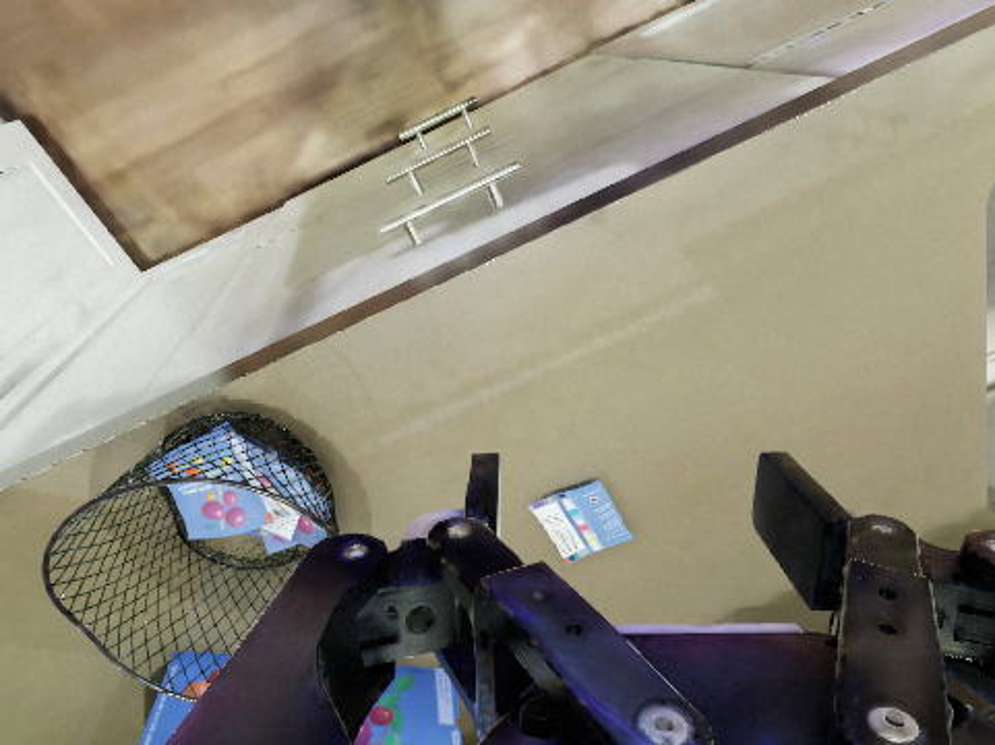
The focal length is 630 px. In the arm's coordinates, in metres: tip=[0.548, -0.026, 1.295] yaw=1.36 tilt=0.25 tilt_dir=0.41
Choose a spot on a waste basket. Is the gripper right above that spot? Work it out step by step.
Waste basket: at (58, 605)
Where the gripper would land: (435, 94)
Offset right in the picture ~ -0.279 m
Offset up in the picture ~ -0.195 m
Picture right, in the arm's axes = (cos(yaw), sin(yaw)) = (cos(1.36), sin(1.36)) = (0.209, 0.978)
Picture up, in the arm's axes = (-sin(yaw), cos(yaw)) = (-0.978, 0.209)
Move = offset right * picture right + offset up * picture up = -0.279 * (0.209, 0.978) + (-0.195) * (-0.978, 0.209) = (0.132, -0.314) m
Target = tip + move = (0.548, -0.026) + (0.132, -0.314) = (0.680, -0.340) m
Length of the move = sqrt(0.132**2 + (-0.314)**2) = 0.341 m
Lined up (within 0.02 m)? 0.341 >= 0.02, so no
